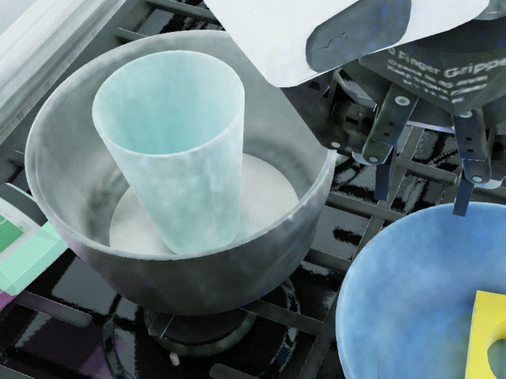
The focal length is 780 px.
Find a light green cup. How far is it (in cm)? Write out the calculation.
Pixel: (147, 123)
Edges: (168, 51), (168, 248)
Span in the image = 248 - 51 = 197 px
Real span ≈ 13.3 cm
Distance from the camera = focal length · real span / span in the image = 780 · 13.3 / 197 = 52.7 cm
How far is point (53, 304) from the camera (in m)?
0.52
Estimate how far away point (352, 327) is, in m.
0.47
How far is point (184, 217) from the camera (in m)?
0.49
